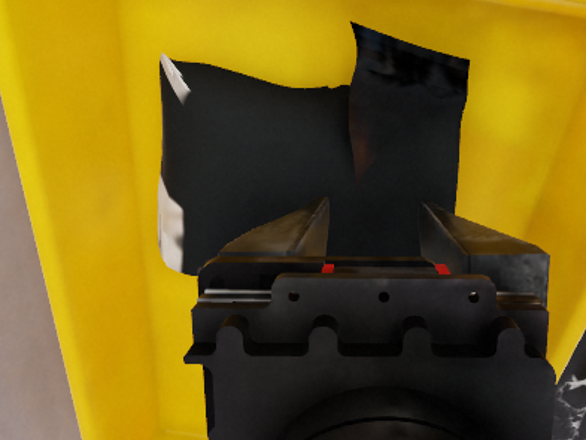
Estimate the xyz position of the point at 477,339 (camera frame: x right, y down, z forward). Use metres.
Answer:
(0.042, 0.027, 0.096)

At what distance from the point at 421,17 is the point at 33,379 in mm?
284

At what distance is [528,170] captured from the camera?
21.1 cm

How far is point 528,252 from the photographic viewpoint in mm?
108

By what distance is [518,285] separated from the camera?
0.110 m

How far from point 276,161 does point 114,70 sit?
3.45 inches

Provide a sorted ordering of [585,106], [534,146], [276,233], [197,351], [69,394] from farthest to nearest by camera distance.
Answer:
[69,394], [534,146], [585,106], [276,233], [197,351]

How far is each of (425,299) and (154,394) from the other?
1.010 ft

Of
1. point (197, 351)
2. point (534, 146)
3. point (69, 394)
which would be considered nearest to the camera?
point (197, 351)

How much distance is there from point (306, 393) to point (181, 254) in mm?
170

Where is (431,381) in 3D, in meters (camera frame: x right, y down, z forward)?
(0.031, 0.034, 0.094)

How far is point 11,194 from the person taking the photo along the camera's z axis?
0.782ft

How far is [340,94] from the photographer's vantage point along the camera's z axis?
0.673 feet

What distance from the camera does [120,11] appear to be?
0.211 meters

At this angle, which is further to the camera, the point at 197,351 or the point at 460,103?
the point at 460,103

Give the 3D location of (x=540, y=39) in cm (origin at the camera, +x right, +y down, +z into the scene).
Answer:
(11.3, -8.2, 17.8)

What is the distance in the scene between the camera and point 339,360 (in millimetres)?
96

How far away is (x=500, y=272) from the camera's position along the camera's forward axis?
109 mm

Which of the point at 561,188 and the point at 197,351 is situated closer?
the point at 197,351

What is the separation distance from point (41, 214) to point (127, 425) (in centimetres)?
18.4

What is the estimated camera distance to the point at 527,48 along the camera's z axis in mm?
181

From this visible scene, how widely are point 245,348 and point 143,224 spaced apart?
0.193m
